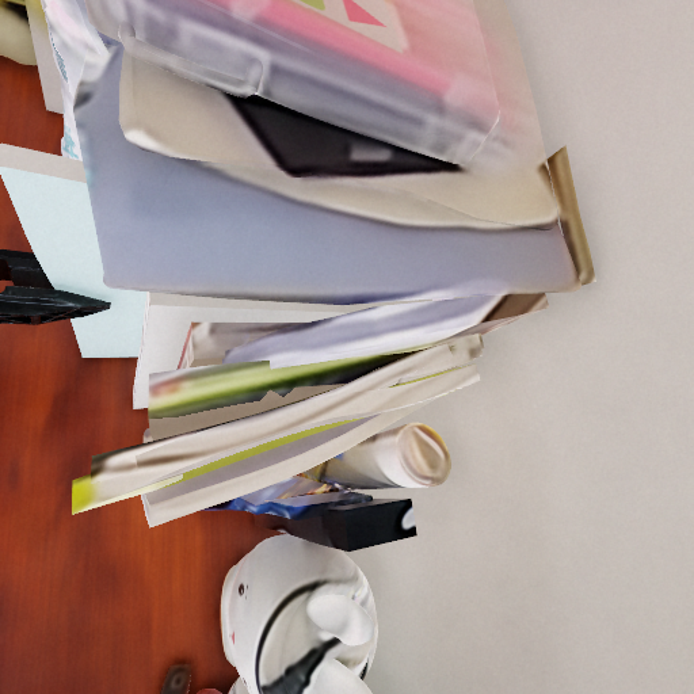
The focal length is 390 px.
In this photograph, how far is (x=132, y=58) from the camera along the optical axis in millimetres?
129

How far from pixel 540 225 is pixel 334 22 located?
119 mm

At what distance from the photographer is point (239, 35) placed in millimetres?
121

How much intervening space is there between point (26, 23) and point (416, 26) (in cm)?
45.0

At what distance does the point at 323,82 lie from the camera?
13.4cm

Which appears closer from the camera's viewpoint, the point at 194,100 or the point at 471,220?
the point at 194,100

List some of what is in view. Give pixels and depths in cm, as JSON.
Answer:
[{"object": "upright book", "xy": [153, 471], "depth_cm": 13.4}]

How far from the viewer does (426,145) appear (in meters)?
0.16

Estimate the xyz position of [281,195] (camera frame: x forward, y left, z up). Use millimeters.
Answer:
(148, 25, 57)

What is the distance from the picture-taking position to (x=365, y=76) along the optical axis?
13.4 centimetres

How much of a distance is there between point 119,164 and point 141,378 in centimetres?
18.0

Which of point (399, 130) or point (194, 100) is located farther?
point (399, 130)

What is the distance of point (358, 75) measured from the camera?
13.3 centimetres

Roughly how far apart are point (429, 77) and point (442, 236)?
58 mm

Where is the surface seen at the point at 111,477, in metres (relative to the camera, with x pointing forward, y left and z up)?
(0.129, 0.077, -0.043)

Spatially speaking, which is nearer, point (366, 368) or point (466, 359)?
point (366, 368)

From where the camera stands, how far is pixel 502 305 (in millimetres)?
190

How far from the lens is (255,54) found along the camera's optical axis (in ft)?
0.41
